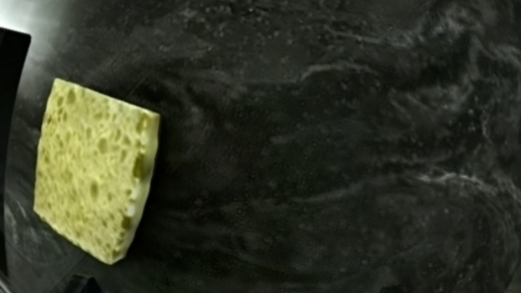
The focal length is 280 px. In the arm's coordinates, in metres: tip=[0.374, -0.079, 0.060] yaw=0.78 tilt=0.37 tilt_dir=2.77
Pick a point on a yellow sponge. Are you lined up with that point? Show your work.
Yellow sponge: pixel (83, 156)
Going straight down, the gripper lands at: (257, 236)
Offset right in the image ≈ -0.084 m
Offset up in the image ≈ 0.038 m
Image right, in the arm's axes = (cos(yaw), sin(yaw)) = (cos(0.78), sin(0.78)) = (0.711, 0.703)
Image up, in the arm's axes = (-sin(yaw), cos(yaw)) = (-0.703, 0.711)
Move = offset right × image right + offset up × image up = -0.084 × (0.711, 0.703) + 0.038 × (-0.703, 0.711) = (-0.086, -0.032) m
Target = tip + move = (0.374, -0.079) + (-0.086, -0.032) = (0.288, -0.111) m
Distance to move = √((-0.086)² + (-0.032)²) = 0.092 m
Lined up (within 0.02 m)? 0.092 ≥ 0.02, so no
